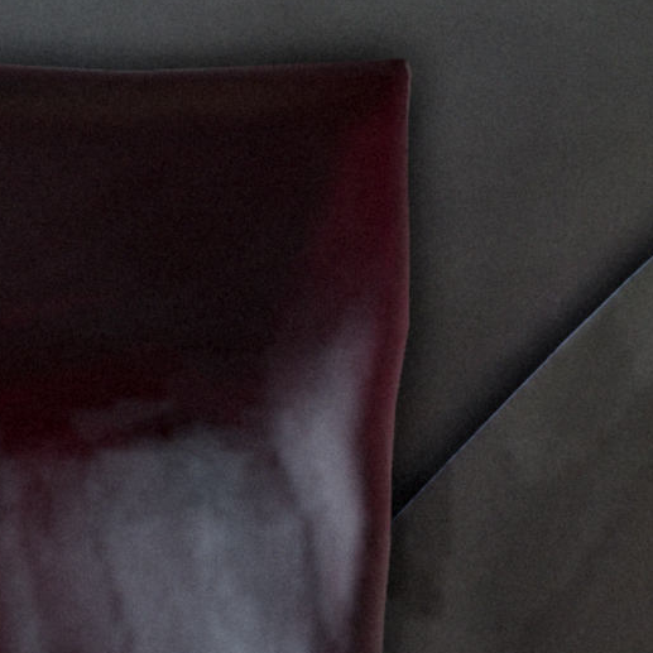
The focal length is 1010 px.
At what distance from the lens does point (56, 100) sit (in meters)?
0.071

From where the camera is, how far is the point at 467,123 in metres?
0.099

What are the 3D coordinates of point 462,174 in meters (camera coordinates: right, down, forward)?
(0.013, -0.014, 0.100)

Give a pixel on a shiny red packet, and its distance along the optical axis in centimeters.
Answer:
(167,407), 7.5 centimeters

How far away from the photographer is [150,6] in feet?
0.307

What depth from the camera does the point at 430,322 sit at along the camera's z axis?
0.344 ft

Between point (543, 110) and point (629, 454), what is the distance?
3.7 centimetres

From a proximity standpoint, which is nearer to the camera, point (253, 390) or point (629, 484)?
point (253, 390)

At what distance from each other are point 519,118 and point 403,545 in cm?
4.5

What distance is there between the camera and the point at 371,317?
7.9 centimetres

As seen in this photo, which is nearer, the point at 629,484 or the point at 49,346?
the point at 49,346

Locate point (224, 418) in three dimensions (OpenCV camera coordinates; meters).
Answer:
(-0.008, 0.007, 0.076)

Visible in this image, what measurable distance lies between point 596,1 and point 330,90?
34mm

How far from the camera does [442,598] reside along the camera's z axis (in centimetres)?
11.2

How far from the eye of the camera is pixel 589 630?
0.115 meters

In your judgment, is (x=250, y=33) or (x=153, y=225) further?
(x=250, y=33)

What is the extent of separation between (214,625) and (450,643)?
3.9cm

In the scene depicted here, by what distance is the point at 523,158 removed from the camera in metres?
0.100
